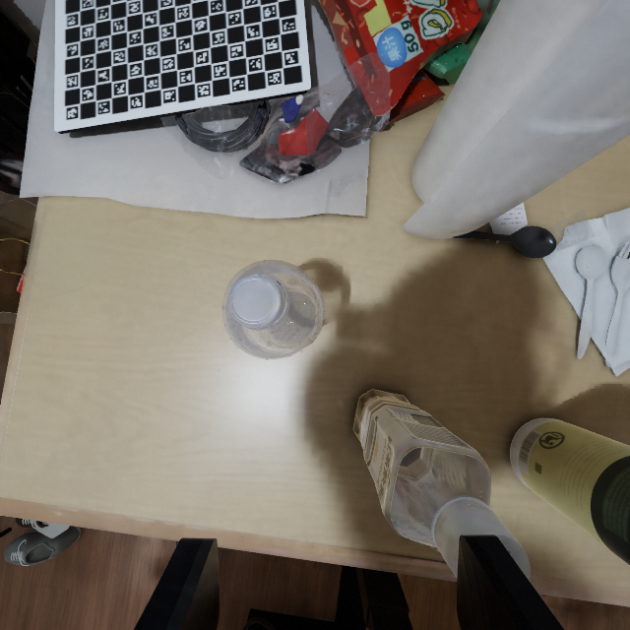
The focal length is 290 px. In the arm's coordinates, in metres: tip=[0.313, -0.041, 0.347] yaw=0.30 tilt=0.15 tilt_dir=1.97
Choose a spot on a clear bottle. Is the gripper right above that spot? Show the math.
Clear bottle: pixel (399, 457)
Where the gripper would land: (323, 378)
Gap right in the picture ~ 0.043 m
Gap up in the picture ~ -0.022 m
Picture right, in the arm's axes = (cos(yaw), sin(yaw)) = (cos(0.30), sin(0.30)) = (0.955, 0.296)
Picture up, in the arm's axes = (-sin(yaw), cos(yaw)) = (-0.296, 0.955)
Move = gap right * picture right + gap up * picture up = 0.043 * (0.955, 0.296) + (-0.022) * (-0.296, 0.955) = (0.048, -0.008) m
Goal = tip + move = (0.313, -0.041) + (0.048, -0.008) = (0.361, -0.049) m
Length of the move = sqrt(0.048**2 + (-0.008)**2) = 0.049 m
Lined up (within 0.02 m)? 0.049 >= 0.02, so no
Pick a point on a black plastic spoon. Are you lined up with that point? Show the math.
Black plastic spoon: pixel (542, 240)
Where the gripper would land: (323, 378)
Gap right in the picture ~ 0.257 m
Gap up in the picture ~ 0.159 m
Picture right, in the arm's axes = (cos(yaw), sin(yaw)) = (cos(0.30), sin(0.30)) = (0.955, 0.296)
Picture up, in the arm's axes = (-sin(yaw), cos(yaw)) = (-0.296, 0.955)
Move = gap right * picture right + gap up * picture up = 0.257 * (0.955, 0.296) + 0.159 * (-0.296, 0.955) = (0.198, 0.228) m
Goal = tip + move = (0.313, -0.041) + (0.198, 0.228) = (0.511, 0.187) m
Length of the move = sqrt(0.198**2 + 0.228**2) = 0.302 m
Lined up (within 0.02 m)? 0.302 >= 0.02, so no
